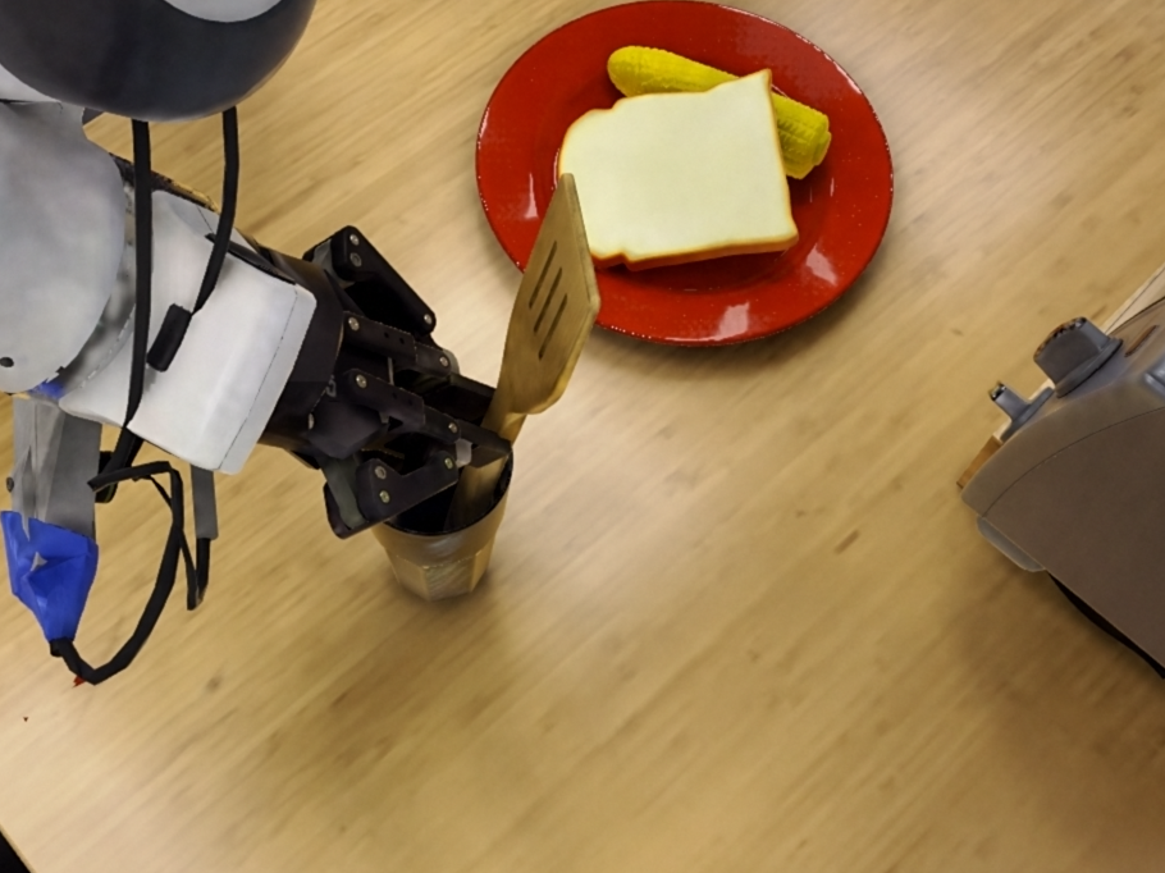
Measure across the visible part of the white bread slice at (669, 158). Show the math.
Actual span ≈ 10.7 cm
Edge pixels: (659, 92), (687, 262)
Span in pixels = √((687 - 659)² + (262 - 92)²) = 172 px
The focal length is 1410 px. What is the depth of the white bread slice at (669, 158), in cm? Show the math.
Depth = focal length × actual span / span in pixels = 1410 × 10.7 / 172 = 87.7 cm
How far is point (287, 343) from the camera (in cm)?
43.5
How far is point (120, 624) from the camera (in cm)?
75.6
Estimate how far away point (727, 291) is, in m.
0.85
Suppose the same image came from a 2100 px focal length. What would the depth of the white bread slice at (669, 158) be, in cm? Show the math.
Depth = focal length × actual span / span in pixels = 2100 × 10.7 / 172 = 130.6 cm
